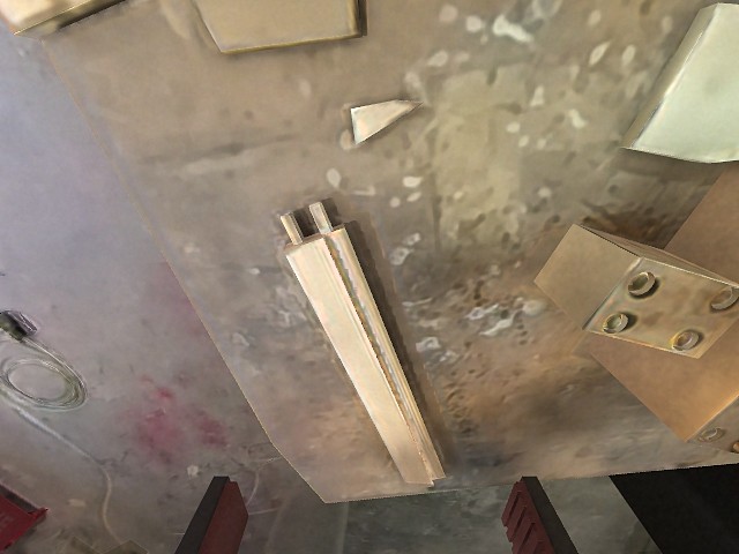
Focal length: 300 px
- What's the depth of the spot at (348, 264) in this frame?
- 19.4 cm or so.
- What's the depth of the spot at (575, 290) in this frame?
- 17.8 cm or so.
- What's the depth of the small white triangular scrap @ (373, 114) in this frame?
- 16.0 cm or so.
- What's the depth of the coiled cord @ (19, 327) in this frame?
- 106.8 cm or so.
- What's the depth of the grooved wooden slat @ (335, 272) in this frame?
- 18.9 cm or so.
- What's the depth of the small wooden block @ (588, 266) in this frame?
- 17.4 cm or so.
